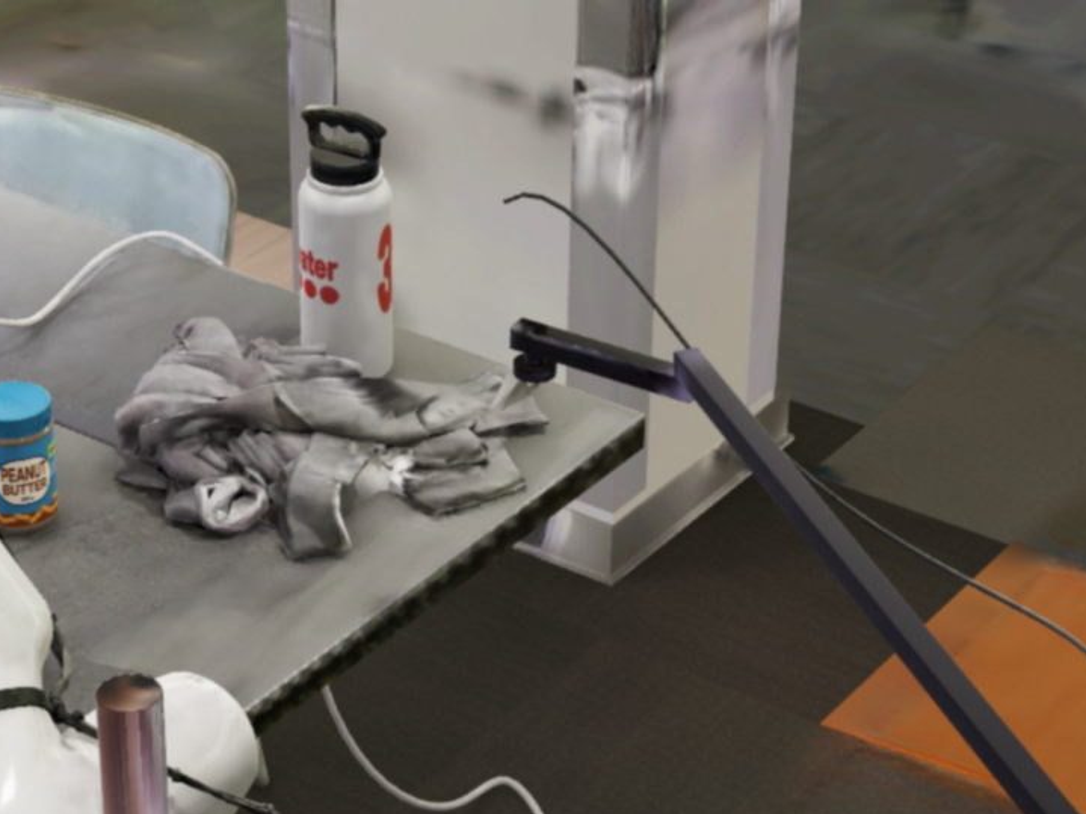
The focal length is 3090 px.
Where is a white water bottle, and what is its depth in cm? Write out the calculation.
Location: (327, 224)
Opposite edges: (299, 271), (392, 271)
Size in the image = 392 - 299 = 93 px
Real size ≈ 9.1 cm
Depth = focal length * real size / size in the image = 3090 * 9.1 / 93 = 302.4 cm
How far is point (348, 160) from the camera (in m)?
2.96
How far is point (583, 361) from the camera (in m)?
2.50
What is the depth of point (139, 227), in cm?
376.0
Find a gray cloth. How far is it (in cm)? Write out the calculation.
Location: (275, 407)
Opposite edges: (115, 414), (526, 484)
Size in the image = sqrt((526 - 115)^2 + (484 - 414)^2) = 417 px
Real size ≈ 39.1 cm
Depth = focal length * real size / size in the image = 3090 * 39.1 / 417 = 289.7 cm
